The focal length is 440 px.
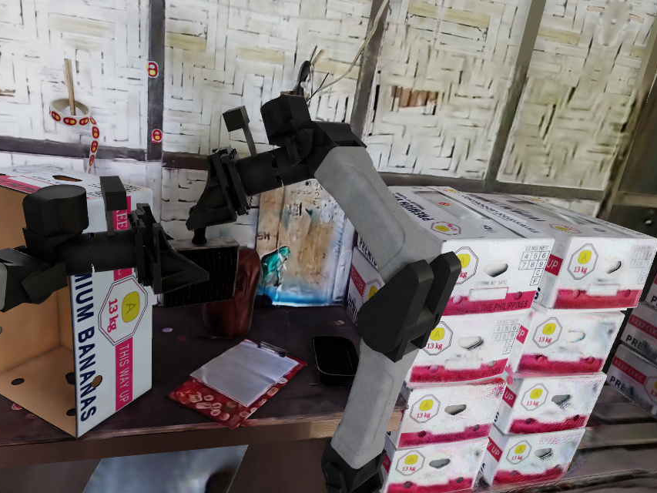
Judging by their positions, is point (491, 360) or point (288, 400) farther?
point (491, 360)

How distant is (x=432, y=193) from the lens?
1.496m

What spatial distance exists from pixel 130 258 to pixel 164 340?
80.4cm

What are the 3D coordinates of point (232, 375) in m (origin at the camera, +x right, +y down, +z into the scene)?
(-0.263, 0.351, 1.192)

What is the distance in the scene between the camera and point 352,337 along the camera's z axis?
151.1cm

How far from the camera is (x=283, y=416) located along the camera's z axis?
1.087 meters

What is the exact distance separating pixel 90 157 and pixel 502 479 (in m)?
1.732

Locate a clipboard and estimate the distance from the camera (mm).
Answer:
(236, 381), 1170 mm

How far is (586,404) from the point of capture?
1.546 meters

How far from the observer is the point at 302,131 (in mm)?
577

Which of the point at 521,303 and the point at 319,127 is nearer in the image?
the point at 319,127

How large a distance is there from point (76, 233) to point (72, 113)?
840 mm

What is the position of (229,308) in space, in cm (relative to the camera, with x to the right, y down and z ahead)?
(-31.1, 19.3, 136.5)

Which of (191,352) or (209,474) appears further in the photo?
(191,352)

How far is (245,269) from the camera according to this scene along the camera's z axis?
4.646ft

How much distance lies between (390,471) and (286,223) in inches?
34.27

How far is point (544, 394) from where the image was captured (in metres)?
1.460

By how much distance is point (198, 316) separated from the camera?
4.903 feet
